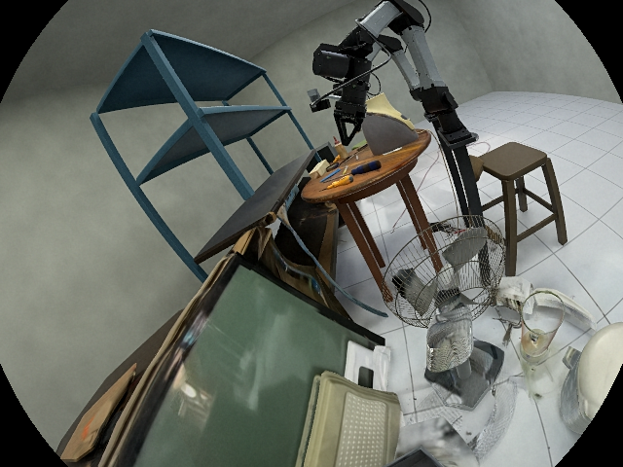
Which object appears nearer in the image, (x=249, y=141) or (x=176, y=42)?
(x=176, y=42)

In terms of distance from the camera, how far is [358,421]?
503mm

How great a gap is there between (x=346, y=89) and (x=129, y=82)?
0.973 m

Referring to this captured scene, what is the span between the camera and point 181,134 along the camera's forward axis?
64.8cm

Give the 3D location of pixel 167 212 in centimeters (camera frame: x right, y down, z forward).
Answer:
(-144.1, -21.0, 202.2)

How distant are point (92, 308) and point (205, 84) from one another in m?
1.730

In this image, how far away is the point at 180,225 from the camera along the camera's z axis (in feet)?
6.967

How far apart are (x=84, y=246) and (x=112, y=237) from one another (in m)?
0.275

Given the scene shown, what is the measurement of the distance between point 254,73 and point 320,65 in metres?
1.664

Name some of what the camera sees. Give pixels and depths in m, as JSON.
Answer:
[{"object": "blue handled screwdriver", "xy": [359, 170], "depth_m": 0.727}, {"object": "outer casing", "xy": [375, 106], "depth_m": 0.719}, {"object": "brown stool", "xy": [509, 170], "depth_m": 0.615}, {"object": "metal rack", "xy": [201, 79], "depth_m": 1.135}, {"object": "clear blender jar", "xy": [553, 315], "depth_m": 0.401}]

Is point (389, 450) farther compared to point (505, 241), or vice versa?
point (505, 241)

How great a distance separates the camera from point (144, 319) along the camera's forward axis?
1.381 m

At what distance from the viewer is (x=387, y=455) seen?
43.0 centimetres

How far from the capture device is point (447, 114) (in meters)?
0.516

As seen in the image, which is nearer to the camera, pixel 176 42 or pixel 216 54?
pixel 176 42

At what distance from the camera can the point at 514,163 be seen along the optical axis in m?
0.622

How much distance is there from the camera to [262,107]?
44.13 inches

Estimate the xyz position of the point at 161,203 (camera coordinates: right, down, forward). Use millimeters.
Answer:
(-1501, -296, 1974)
